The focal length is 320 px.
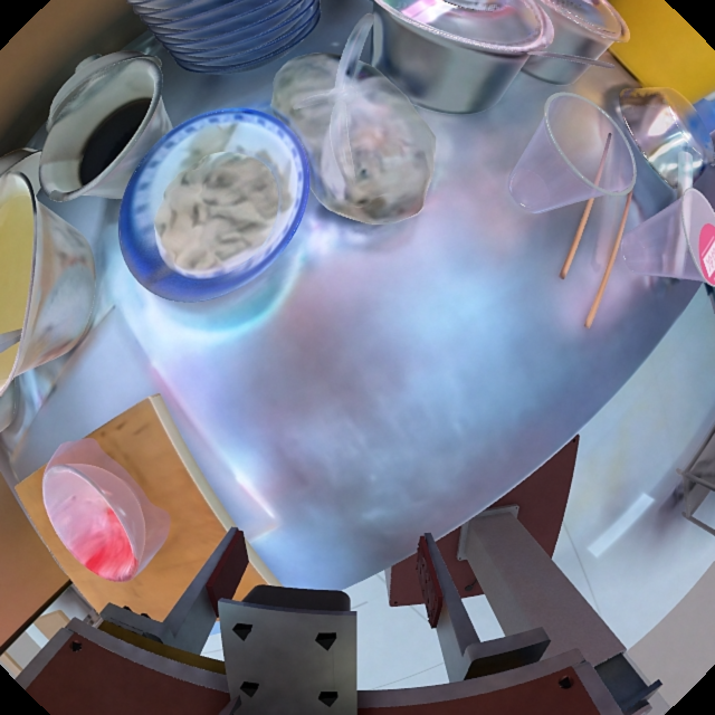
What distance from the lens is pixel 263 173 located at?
0.768 ft

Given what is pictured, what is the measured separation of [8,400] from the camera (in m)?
0.26

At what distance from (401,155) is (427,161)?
0.02m

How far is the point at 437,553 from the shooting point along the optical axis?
12.0 centimetres

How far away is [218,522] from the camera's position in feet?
0.90

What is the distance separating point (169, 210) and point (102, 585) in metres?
0.51

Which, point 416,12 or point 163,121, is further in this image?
point 163,121

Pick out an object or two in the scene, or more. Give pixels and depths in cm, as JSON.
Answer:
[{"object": "translucent container", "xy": [131, 539], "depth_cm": 20.2}, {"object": "clear plastic cup", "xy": [689, 245], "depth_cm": 16.7}, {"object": "chopstick", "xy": [596, 304], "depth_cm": 27.8}, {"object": "lidded metal container", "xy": [435, 63], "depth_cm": 19.1}]

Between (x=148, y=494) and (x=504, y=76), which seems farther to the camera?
(x=148, y=494)

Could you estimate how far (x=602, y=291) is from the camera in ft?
0.91

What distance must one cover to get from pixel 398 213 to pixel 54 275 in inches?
12.00

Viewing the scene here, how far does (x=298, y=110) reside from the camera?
211mm

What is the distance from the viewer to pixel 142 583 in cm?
28.3

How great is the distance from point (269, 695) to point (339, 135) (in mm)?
282

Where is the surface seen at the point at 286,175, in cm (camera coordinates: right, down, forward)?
(-6.0, -15.3, 24.0)

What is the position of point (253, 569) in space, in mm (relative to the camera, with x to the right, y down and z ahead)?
(-110, 224, 280)

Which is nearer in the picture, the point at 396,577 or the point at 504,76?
the point at 504,76

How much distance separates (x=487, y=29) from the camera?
146mm
